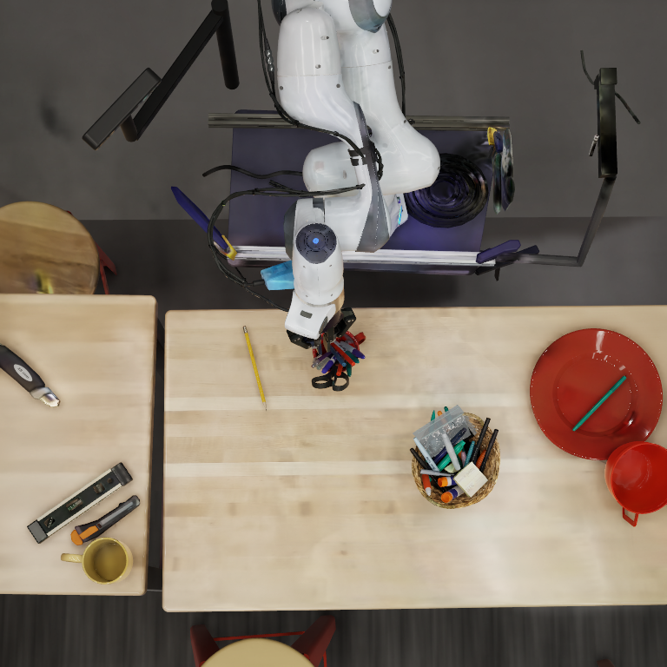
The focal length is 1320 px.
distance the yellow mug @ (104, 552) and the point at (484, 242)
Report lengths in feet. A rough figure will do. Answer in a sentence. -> The estimated distance from the point at (484, 242) to the yellow mug @ (104, 552) is 5 ft.
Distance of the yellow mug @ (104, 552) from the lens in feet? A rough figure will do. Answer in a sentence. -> The distance between the camera and the yellow mug @ (104, 552) comes out to 8 ft.
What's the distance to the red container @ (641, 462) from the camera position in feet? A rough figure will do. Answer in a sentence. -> Seen from the camera, the red container @ (641, 462) lies at a depth of 9 ft.
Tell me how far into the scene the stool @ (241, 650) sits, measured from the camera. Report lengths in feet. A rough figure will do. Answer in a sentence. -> Relative to the camera, the stool @ (241, 650) sits at a depth of 9 ft.
